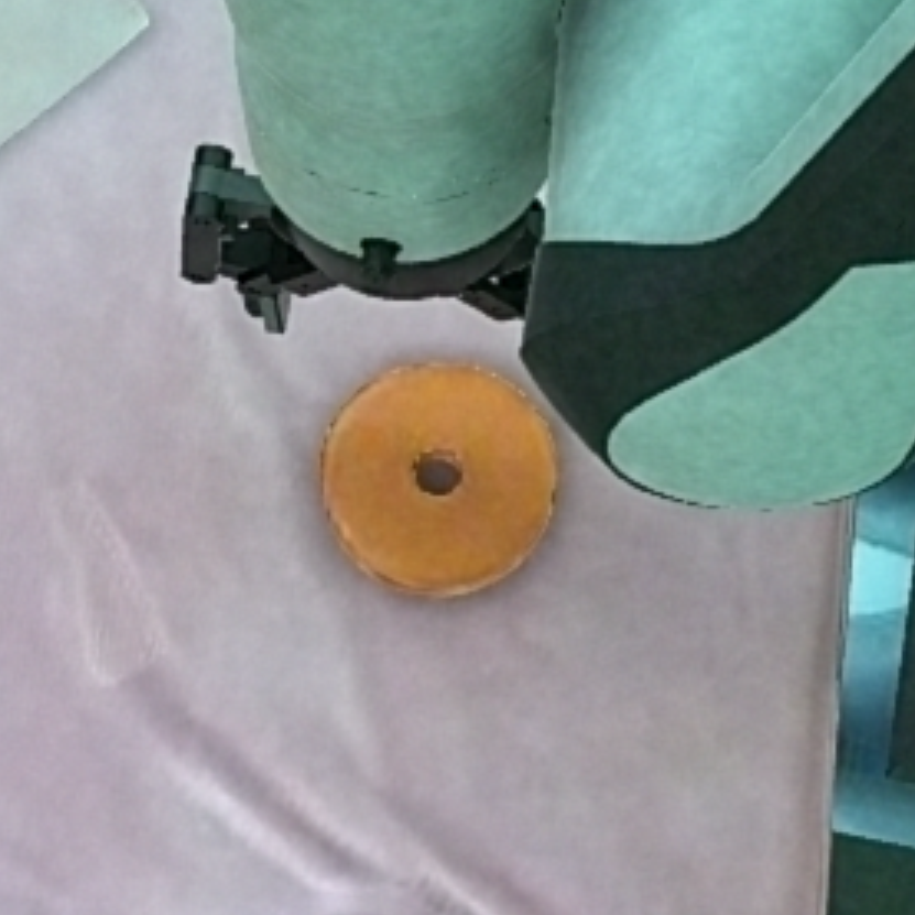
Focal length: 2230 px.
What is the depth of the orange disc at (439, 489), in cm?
85.8
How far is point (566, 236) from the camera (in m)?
0.48
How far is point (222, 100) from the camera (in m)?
0.90
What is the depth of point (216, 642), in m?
0.83
